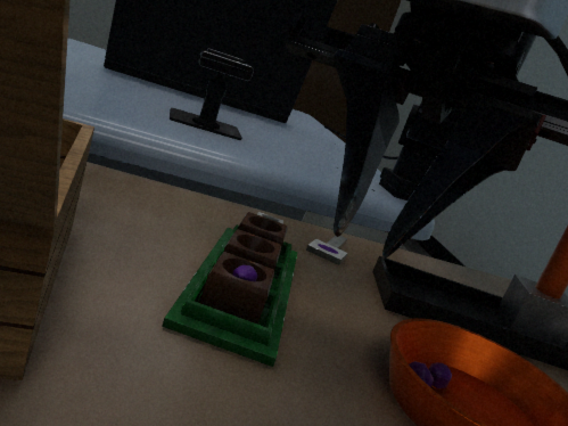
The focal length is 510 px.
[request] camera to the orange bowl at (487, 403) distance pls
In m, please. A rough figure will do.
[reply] 0.26 m
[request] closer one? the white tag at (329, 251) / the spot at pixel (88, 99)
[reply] The white tag at (329, 251)
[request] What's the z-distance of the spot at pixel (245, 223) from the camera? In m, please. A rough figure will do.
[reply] 0.32 m
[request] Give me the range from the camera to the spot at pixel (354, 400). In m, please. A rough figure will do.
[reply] 0.23 m
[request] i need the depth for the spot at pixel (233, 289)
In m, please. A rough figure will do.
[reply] 0.24 m
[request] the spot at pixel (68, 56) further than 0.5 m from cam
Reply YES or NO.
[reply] YES
